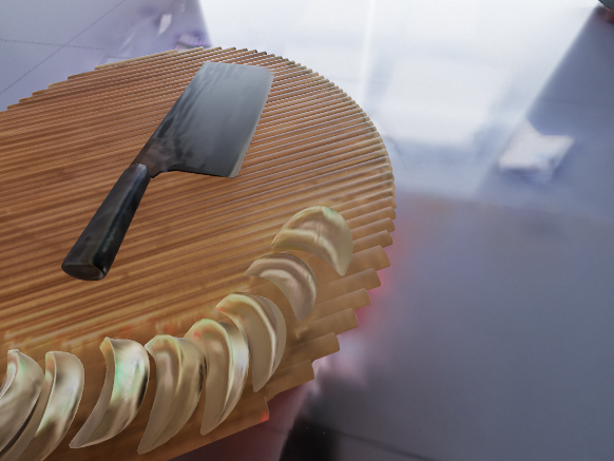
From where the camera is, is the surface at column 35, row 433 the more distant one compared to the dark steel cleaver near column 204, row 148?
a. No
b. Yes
a
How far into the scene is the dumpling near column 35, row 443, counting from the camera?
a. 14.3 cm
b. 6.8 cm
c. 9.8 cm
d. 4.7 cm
a
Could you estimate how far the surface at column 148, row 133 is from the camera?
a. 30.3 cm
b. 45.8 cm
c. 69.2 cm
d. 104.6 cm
a
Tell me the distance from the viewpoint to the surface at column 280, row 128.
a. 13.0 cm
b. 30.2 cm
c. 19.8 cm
b
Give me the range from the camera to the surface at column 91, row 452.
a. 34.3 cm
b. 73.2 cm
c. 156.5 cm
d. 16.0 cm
d
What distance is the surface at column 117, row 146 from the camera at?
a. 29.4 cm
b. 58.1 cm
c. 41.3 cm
a
